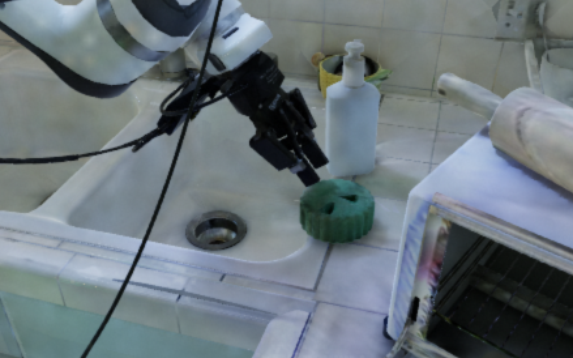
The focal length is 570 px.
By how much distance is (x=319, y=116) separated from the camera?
1.06 meters

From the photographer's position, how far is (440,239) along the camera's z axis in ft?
1.62

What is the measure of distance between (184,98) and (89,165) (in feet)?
1.10

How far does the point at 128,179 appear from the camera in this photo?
39.56 inches

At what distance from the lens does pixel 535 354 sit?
549 mm

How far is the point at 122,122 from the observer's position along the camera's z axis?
119.3 cm

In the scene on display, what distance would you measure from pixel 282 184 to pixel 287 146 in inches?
17.30

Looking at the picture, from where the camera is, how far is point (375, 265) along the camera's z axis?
70.9cm

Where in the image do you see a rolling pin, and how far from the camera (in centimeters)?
(546, 144), 47.8 centimeters

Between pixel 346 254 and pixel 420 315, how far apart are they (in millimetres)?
187

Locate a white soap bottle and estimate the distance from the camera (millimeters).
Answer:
[362,106], 814 millimeters

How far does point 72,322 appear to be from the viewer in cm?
75.9

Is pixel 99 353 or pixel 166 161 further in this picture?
pixel 166 161

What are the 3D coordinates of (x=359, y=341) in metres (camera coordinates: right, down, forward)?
(0.078, 0.173, 0.610)

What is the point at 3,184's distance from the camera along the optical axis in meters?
1.21

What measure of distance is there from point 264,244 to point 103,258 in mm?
379

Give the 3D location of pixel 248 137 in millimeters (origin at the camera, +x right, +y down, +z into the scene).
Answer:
(-74, -81, 1127)

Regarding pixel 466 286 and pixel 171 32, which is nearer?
pixel 171 32

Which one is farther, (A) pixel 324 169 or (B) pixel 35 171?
(B) pixel 35 171

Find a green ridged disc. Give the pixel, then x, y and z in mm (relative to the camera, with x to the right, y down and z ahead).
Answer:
[351, 207], at (84, 36, 736)
